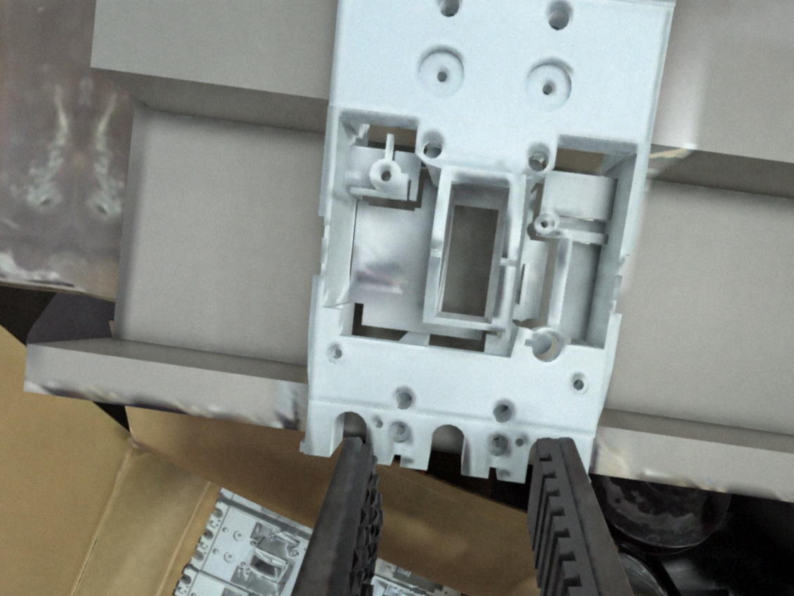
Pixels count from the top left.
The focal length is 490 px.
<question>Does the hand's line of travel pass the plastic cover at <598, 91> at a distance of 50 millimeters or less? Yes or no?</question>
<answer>no</answer>
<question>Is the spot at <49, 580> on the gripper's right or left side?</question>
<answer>left</answer>
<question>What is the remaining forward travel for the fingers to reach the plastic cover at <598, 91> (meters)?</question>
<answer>0.054</answer>
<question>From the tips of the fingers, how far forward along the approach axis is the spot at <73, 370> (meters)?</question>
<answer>0.049</answer>
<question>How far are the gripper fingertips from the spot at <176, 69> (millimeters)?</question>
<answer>143</answer>
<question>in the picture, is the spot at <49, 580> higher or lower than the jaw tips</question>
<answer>lower</answer>
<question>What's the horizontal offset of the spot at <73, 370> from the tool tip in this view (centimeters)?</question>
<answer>left 11.5</answer>
